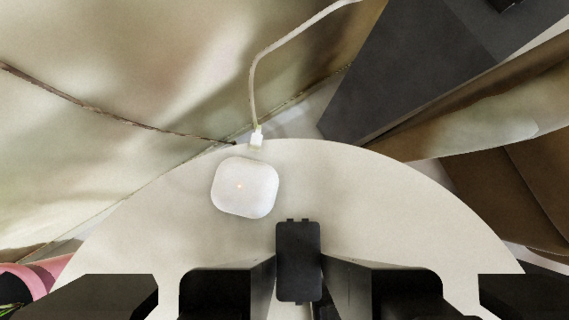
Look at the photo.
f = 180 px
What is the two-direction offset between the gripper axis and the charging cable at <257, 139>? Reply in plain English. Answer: Move 36 mm to the left and 96 mm up.
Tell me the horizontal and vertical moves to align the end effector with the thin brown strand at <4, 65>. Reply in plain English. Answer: The offset is 300 mm to the left and 176 mm up.
